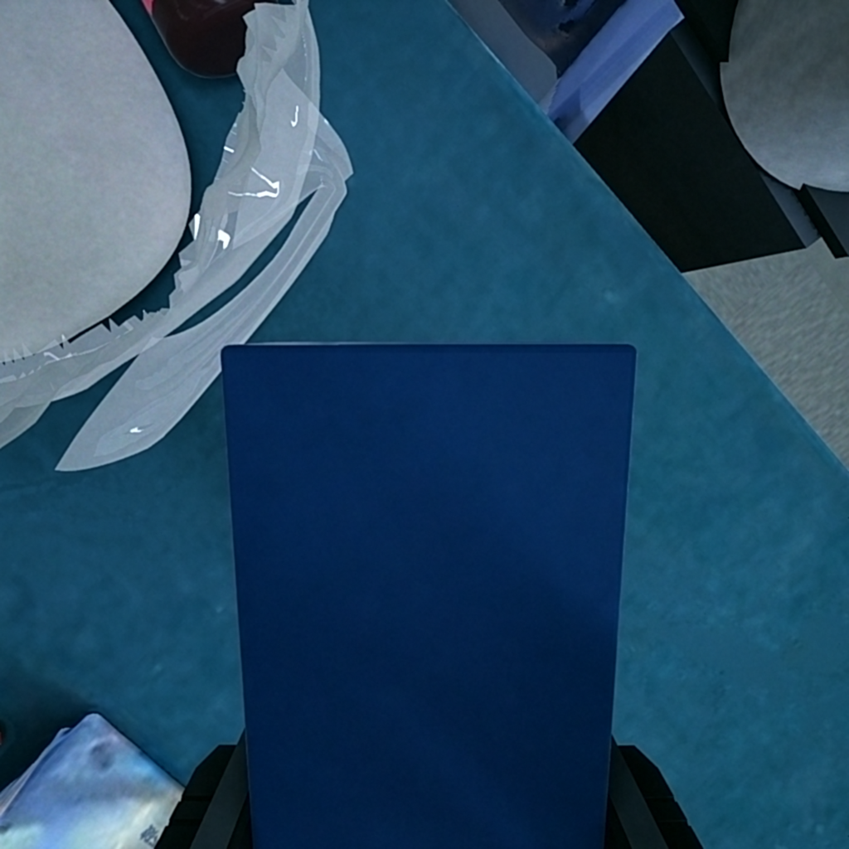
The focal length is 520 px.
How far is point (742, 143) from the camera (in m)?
0.279
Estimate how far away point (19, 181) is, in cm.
24.3
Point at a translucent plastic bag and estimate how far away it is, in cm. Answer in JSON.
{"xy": [284, 87], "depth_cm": 23.6}
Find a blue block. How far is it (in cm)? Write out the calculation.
Position in the image: (384, 697)
Opposite edges: (236, 595), (620, 595)
Span in the image = 620 - 236 = 384 px
True span ≈ 5.0 cm
Distance from the camera = focal length * true span / span in the image = 520 * 5.0 / 384 = 6.8 cm
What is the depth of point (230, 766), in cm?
8.4
